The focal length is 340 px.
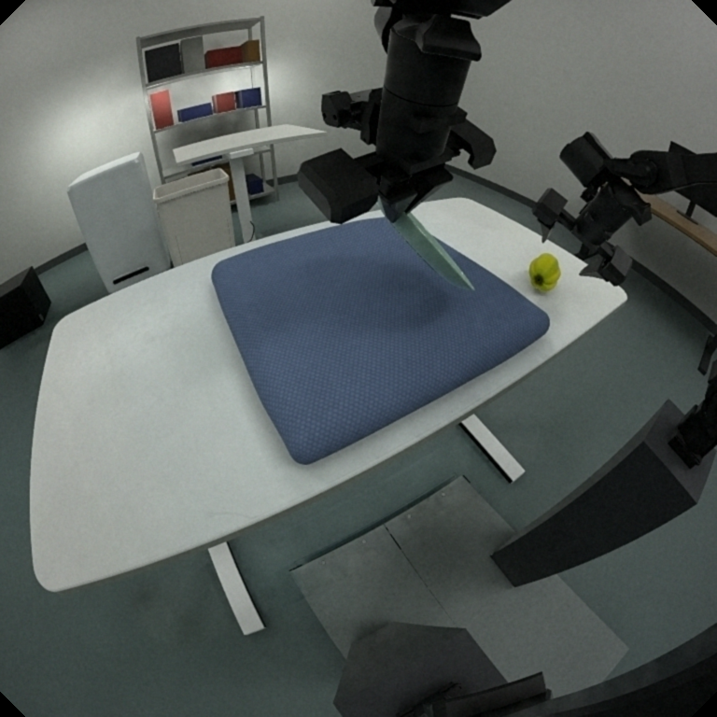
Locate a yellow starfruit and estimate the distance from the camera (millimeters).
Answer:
(539, 273), 550 millimeters

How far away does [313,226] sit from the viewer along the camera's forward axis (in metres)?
0.77

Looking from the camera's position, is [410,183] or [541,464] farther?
[541,464]

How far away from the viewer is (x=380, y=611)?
2.558 feet

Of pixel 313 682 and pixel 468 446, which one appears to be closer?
pixel 313 682

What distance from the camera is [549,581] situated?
794mm

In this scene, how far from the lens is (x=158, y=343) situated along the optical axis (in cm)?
49.1

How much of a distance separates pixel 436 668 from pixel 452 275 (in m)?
0.39

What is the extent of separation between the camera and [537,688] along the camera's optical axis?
0.10 meters

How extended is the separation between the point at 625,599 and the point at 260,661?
3.946ft

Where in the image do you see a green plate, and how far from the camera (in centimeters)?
(416, 243), 33.0 centimeters

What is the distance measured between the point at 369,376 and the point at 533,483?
1.01 meters

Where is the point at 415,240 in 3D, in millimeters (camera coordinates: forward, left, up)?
(328, -59, 121)

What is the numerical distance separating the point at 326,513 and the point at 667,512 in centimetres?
93.1

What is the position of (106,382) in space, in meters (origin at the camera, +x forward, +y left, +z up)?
(0.431, 0.399, -0.038)

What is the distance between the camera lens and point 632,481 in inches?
15.05

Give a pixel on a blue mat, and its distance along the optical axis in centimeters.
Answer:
(327, 344), 41.3 centimeters

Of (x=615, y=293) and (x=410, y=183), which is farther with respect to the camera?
(x=615, y=293)

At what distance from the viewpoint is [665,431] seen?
35.9 centimetres

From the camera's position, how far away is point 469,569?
2.817ft
